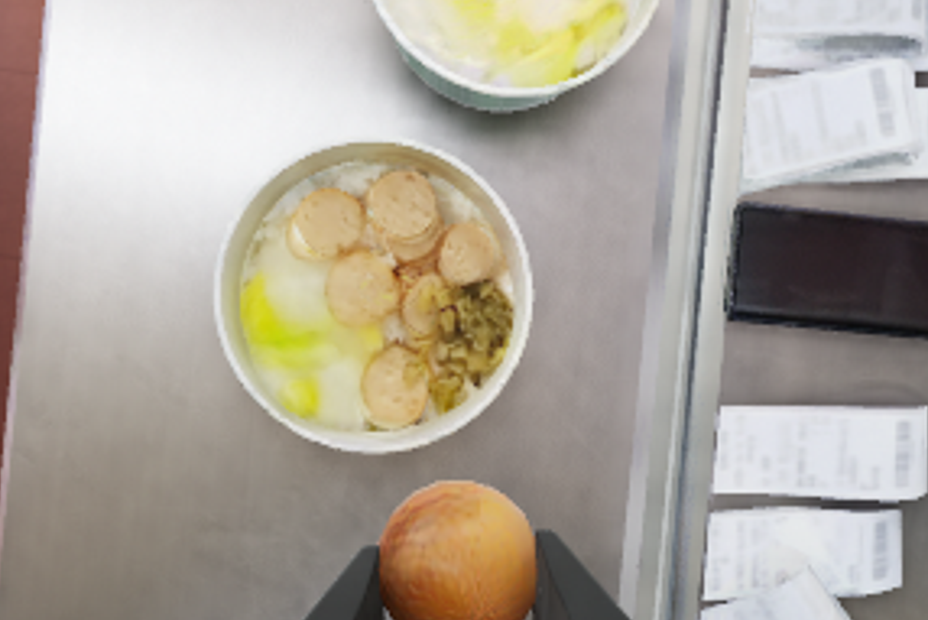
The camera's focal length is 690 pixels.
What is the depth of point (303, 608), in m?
0.423
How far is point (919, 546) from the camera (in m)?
0.453
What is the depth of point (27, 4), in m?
1.105
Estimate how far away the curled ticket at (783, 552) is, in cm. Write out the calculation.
True size ~ 13.0 cm
Edge pixels: (707, 554), (901, 549)
Apparent size = sqrt((901 - 707)**2 + (554 - 549)**2) = 194 px
Depth = focal length * true size / apparent size = 690 * 13.0 / 194 = 46.2 cm
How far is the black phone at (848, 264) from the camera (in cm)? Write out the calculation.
True size ~ 7.3 cm
Edge pixels: (842, 330), (854, 214)
Apparent size = sqrt((854 - 842)**2 + (330 - 214)**2) = 117 px
Depth = focal length * true size / apparent size = 690 * 7.3 / 117 = 43.1 cm
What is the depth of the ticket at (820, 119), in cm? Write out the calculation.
True size ~ 10.6 cm
Edge pixels: (743, 132), (914, 104)
Apparent size = sqrt((914 - 743)**2 + (132 - 104)**2) = 173 px
Depth = focal length * true size / apparent size = 690 * 10.6 / 173 = 42.3 cm
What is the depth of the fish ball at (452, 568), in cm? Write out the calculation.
True size ~ 2.3 cm
Edge pixels: (379, 568), (534, 568)
Apparent size = 534 - 379 = 155 px
Depth = focal length * true size / apparent size = 690 * 2.3 / 155 = 10.2 cm
